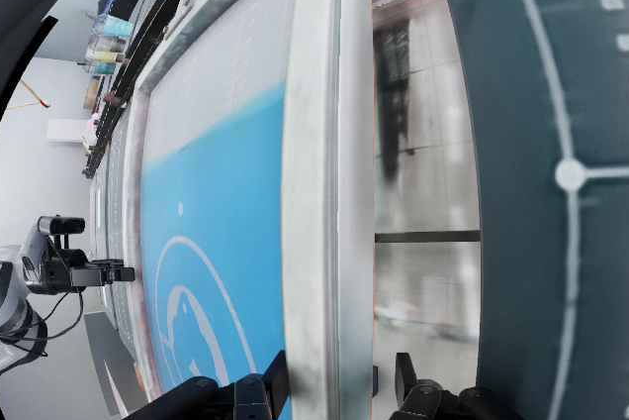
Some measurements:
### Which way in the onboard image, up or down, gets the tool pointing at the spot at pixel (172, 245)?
up

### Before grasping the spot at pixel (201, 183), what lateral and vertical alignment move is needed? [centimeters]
left by 13.1 centimetres; up by 11.2 centimetres

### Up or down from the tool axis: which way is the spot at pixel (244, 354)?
down

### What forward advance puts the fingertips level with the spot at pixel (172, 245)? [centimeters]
13.0 centimetres

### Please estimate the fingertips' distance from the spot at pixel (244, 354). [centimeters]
9.5 centimetres

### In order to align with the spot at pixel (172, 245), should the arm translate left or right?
left

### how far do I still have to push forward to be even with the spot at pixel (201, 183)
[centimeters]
8.3 centimetres

